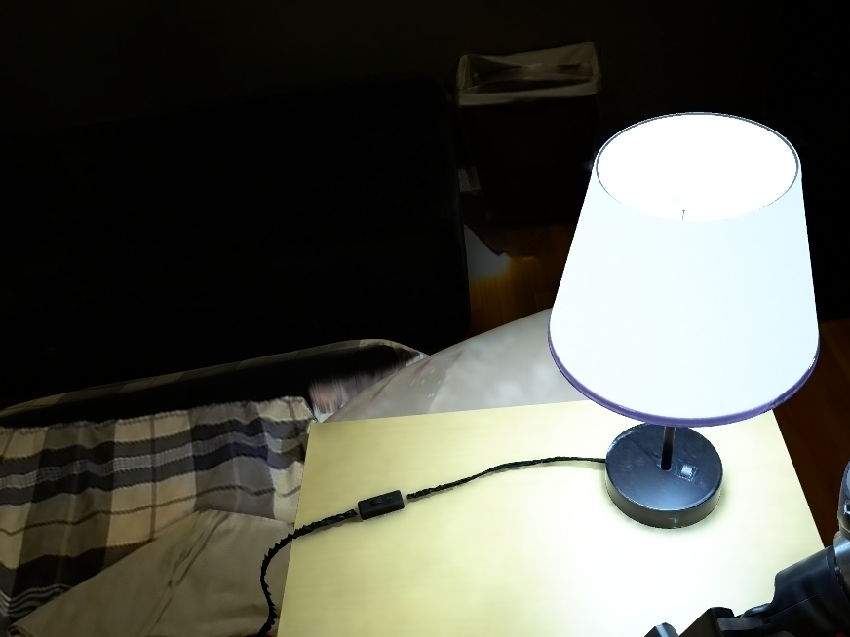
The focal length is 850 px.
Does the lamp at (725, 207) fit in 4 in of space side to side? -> No
